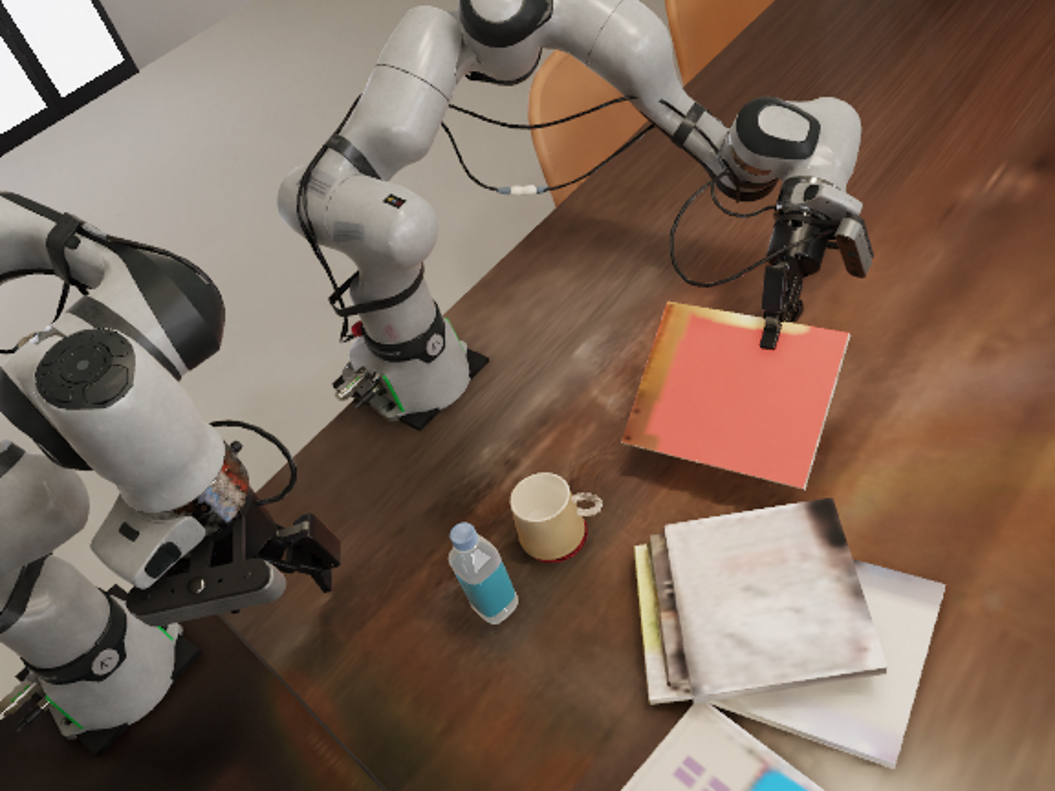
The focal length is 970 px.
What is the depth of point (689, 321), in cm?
134.7
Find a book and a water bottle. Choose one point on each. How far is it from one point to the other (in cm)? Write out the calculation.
Book: pixel (783, 623), depth ≈ 110.8 cm
Water bottle: pixel (480, 575), depth ≈ 116.7 cm
Difference across the image ≈ 35.3 cm
Depth difference = 116.7 - 110.8 = 5.9 cm
Distance = √(difference across the image² + depth difference²) = √(35.3² + 5.9²) = 35.8 cm
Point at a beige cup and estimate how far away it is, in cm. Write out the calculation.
Pixel: (552, 526)
Edge pixels: (511, 499), (584, 535)
Span in the image = √((584 - 511)² + (535 - 499)²) = 81 px
Actual span ≈ 11.2 cm
Distance from the camera = focal length × actual span / span in the image = 970 × 11.2 / 81 = 134.1 cm
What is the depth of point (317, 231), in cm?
131.1
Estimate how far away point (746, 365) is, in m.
1.295
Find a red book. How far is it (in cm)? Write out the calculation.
Pixel: (737, 392)
Edge pixels: (646, 366), (827, 411)
Span in the image = √((827 - 646)² + (411 - 366)²) = 187 px
Actual span ≈ 25.7 cm
Distance from the camera = focal length × actual span / span in the image = 970 × 25.7 / 187 = 133.3 cm
